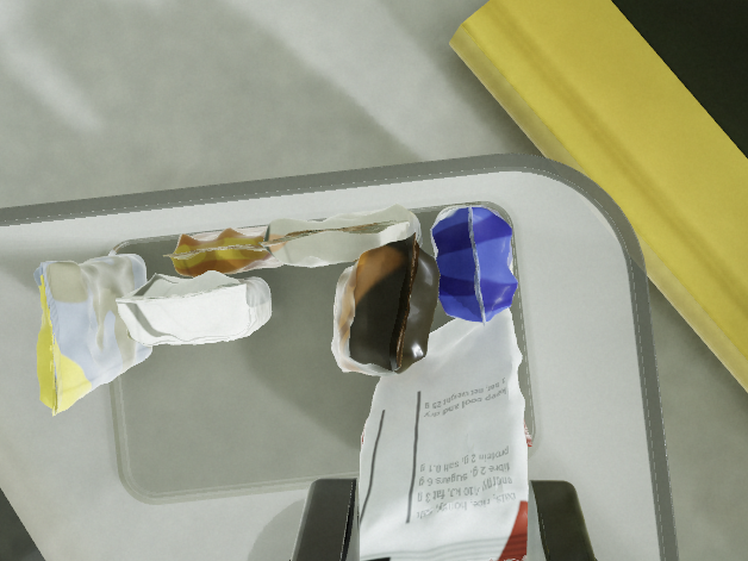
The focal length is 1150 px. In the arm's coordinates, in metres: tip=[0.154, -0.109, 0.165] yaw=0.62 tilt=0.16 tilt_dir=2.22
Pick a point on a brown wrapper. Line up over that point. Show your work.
Brown wrapper: at (372, 300)
Going straight down, the gripper lands at: (442, 357)
Error right in the picture ≈ -0.017 m
Error up in the picture ≈ 0.023 m
Picture right, in the arm's axes = (cos(yaw), sin(yaw)) = (cos(0.62), sin(0.62)) = (0.814, 0.581)
Picture up, in the arm's axes = (-sin(yaw), cos(yaw)) = (-0.581, 0.814)
Move = error right × picture right + error up × picture up = -0.017 × (0.814, 0.581) + 0.023 × (-0.581, 0.814) = (-0.027, 0.009) m
Goal = tip + move = (0.154, -0.109) + (-0.027, 0.009) = (0.127, -0.100) m
Length of the move = √((-0.027)² + 0.009²) = 0.028 m
Lined up to begin with (within 0.02 m)? 0.028 ≥ 0.02, so no
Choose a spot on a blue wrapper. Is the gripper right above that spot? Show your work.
Blue wrapper: at (479, 297)
Going straight down, the gripper lands at: (442, 357)
Error right in the picture ≈ 0.009 m
Error up in the picture ≈ 0.023 m
Picture right, in the arm's axes = (cos(yaw), sin(yaw)) = (cos(0.62), sin(0.62)) = (0.814, 0.581)
Picture up, in the arm's axes = (-sin(yaw), cos(yaw)) = (-0.581, 0.814)
Move = error right × picture right + error up × picture up = 0.009 × (0.814, 0.581) + 0.023 × (-0.581, 0.814) = (-0.006, 0.024) m
Goal = tip + move = (0.154, -0.109) + (-0.006, 0.024) = (0.148, -0.085) m
Length of the move = √((-0.006)² + 0.024²) = 0.025 m
Lined up (within 0.02 m)? 0.025 ≥ 0.02, so no
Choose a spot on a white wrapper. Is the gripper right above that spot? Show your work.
White wrapper: at (203, 298)
Going straight down, the gripper lands at: (442, 357)
Error right in the picture ≈ -0.058 m
Error up in the picture ≈ 0.023 m
Picture right, in the arm's axes = (cos(yaw), sin(yaw)) = (cos(0.62), sin(0.62)) = (0.814, 0.581)
Picture up, in the arm's axes = (-sin(yaw), cos(yaw)) = (-0.581, 0.814)
Move = error right × picture right + error up × picture up = -0.058 × (0.814, 0.581) + 0.023 × (-0.581, 0.814) = (-0.061, -0.015) m
Goal = tip + move = (0.154, -0.109) + (-0.061, -0.015) = (0.093, -0.124) m
Length of the move = √((-0.061)² + (-0.015)²) = 0.063 m
Lined up (within 0.02 m)? 0.063 ≥ 0.02, so no
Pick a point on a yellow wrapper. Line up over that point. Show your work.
Yellow wrapper: at (103, 353)
Going straight down, the gripper lands at: (442, 357)
Error right in the picture ≈ -0.091 m
Error up in the picture ≈ 0.005 m
Picture right, in the arm's axes = (cos(yaw), sin(yaw)) = (cos(0.62), sin(0.62)) = (0.814, 0.581)
Picture up, in the arm's axes = (-sin(yaw), cos(yaw)) = (-0.581, 0.814)
Move = error right × picture right + error up × picture up = -0.091 × (0.814, 0.581) + 0.005 × (-0.581, 0.814) = (-0.077, -0.049) m
Goal = tip + move = (0.154, -0.109) + (-0.077, -0.049) = (0.077, -0.158) m
Length of the move = √((-0.077)² + (-0.049)²) = 0.091 m
Lined up to begin with (within 0.02 m)? 0.091 ≥ 0.02, so no
